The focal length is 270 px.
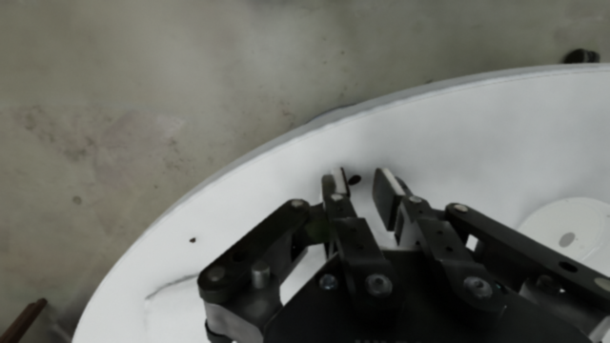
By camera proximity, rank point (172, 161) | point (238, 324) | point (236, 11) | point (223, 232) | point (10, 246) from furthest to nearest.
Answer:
point (10, 246) → point (172, 161) → point (236, 11) → point (223, 232) → point (238, 324)

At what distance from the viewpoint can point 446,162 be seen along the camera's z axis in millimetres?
172

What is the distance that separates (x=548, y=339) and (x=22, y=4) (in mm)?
1236

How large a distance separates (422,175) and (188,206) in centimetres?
15.9

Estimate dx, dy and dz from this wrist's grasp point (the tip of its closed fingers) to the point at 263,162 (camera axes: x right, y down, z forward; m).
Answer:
(-0.059, -0.012, 0.002)

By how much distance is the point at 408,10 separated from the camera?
77.5 centimetres

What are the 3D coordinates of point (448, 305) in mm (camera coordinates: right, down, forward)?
(39, 36, 73)

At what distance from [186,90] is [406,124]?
2.840 ft

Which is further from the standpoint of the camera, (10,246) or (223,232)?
(10,246)

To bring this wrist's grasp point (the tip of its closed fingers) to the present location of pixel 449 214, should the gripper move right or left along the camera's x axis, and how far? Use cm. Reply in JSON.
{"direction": "right", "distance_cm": 3.0}

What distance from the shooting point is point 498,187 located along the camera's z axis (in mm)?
179

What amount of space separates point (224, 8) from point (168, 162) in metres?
0.544

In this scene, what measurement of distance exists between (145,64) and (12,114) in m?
0.507

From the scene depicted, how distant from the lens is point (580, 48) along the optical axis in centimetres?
81.2

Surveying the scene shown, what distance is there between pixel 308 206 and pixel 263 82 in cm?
80.8

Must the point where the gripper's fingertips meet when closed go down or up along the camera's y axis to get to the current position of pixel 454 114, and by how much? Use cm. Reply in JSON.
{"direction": "up", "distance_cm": 4.0}

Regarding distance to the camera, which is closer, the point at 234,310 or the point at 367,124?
the point at 234,310

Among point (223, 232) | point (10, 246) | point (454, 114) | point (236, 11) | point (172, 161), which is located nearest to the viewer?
point (454, 114)

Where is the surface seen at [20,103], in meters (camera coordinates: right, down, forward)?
(-0.935, -0.224, 0.890)

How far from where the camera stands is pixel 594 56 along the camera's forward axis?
0.771 metres

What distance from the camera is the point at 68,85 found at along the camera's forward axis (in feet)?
2.839

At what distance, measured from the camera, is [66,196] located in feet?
3.388

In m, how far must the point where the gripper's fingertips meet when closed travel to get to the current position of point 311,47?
0.749

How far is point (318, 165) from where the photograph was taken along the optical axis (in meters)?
0.174

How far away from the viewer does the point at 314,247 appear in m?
0.178

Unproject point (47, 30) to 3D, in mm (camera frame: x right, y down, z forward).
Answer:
(-763, -419, 801)

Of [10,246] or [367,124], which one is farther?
[10,246]
